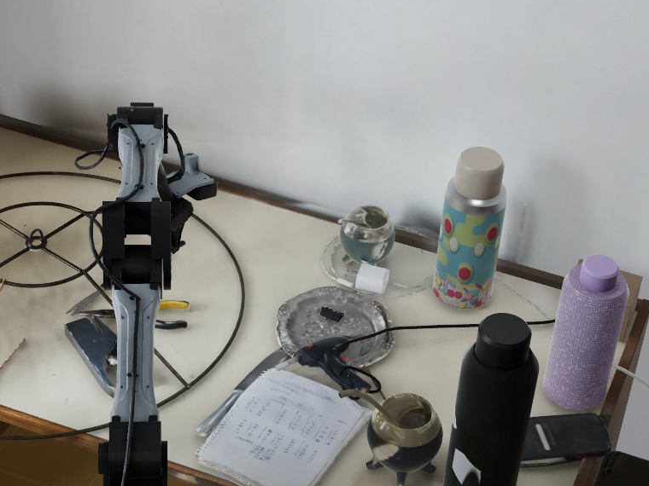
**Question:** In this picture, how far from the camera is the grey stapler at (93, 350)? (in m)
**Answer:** about 2.27 m

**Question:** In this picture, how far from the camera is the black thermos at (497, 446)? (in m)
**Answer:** about 1.99 m

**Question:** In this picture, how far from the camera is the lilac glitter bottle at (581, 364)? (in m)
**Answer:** about 2.20 m

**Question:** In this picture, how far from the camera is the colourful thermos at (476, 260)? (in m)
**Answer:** about 2.36 m

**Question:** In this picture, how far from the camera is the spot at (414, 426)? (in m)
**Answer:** about 2.08 m

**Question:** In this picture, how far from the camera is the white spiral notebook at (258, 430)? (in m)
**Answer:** about 2.17 m

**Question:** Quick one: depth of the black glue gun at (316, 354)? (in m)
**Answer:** about 2.27 m

